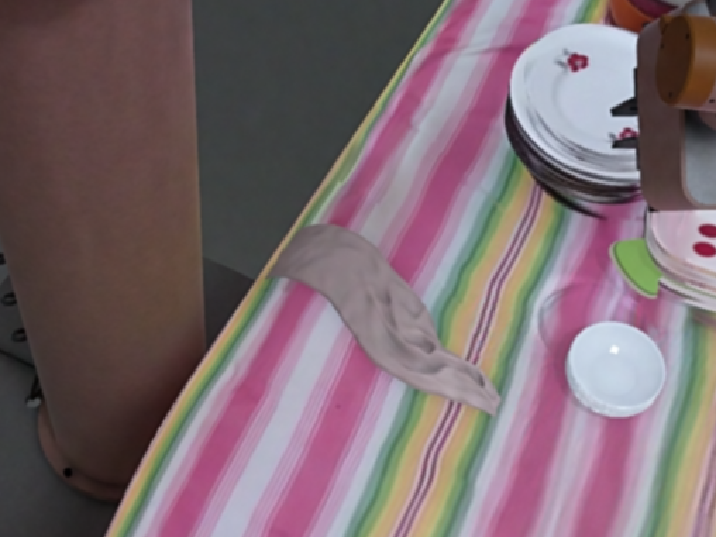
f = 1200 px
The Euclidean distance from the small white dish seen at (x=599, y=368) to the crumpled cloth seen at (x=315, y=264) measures 248 millimeters.
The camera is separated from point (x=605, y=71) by 1091 millimeters.
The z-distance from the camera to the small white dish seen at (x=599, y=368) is 961 millimeters.
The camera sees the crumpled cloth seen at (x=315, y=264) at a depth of 1002 millimeters.
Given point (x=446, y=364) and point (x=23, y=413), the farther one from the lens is point (x=23, y=413).
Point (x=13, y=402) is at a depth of 1462 millimeters.
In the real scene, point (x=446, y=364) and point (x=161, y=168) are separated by 272 millimeters, point to point.
